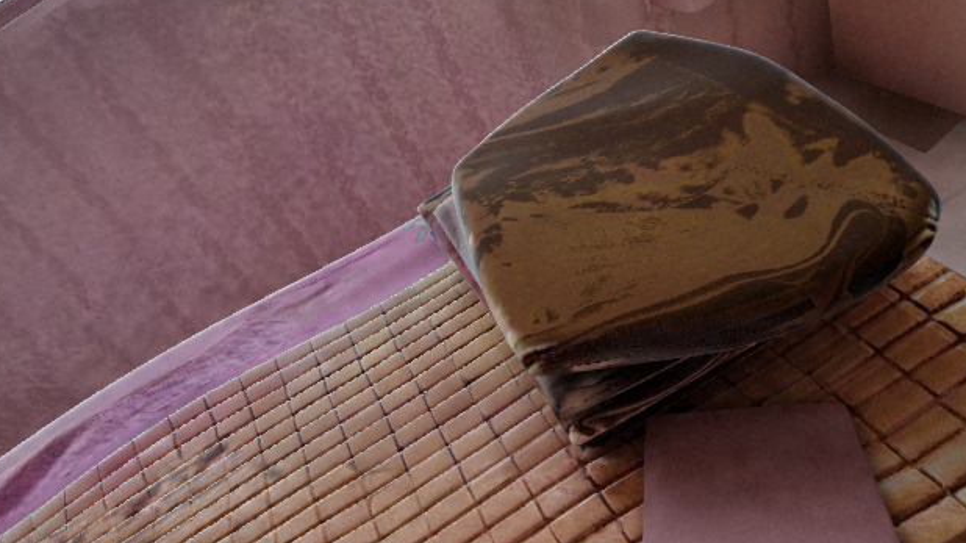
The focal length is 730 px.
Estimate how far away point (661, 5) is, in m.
1.268
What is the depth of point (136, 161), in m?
1.160
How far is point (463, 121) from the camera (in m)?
1.311
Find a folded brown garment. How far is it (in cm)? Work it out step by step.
Position in the image: (665, 197)
Opposite edges: (484, 296), (852, 112)
Span in the image = sqrt((852 - 484)^2 + (296 - 112)^2) = 411 px
Real span: about 23.2 cm
Distance from the camera = focal length * real span / span in the image = 730 * 23.2 / 411 = 41.2 cm
